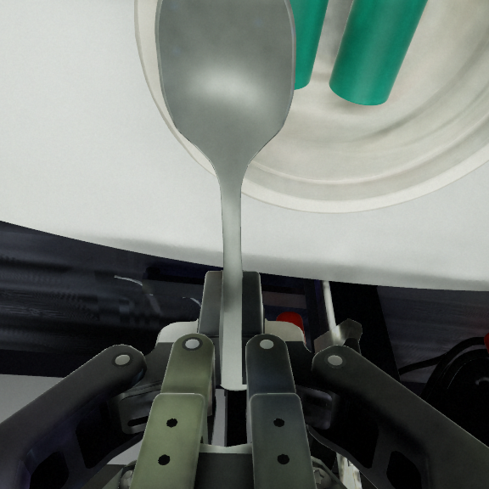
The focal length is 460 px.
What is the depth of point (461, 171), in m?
0.195
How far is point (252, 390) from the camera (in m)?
0.114
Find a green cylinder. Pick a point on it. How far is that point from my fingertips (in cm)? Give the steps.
Where the fingertips would meet: at (234, 294), depth ≈ 17.4 cm
Green cylinder: at (369, 71), depth ≈ 19.1 cm
Ahead = object depth − fingertip depth = 19.1 − 17.4 = 1.7 cm
Right of the fingertips ≈ 5.6 cm
Down from the fingertips ≈ -9.1 cm
Total distance = √(ahead² + right² + down²) = √(1.7² + 5.6² + (-9.1)²) = 10.8 cm
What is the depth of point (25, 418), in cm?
10.6
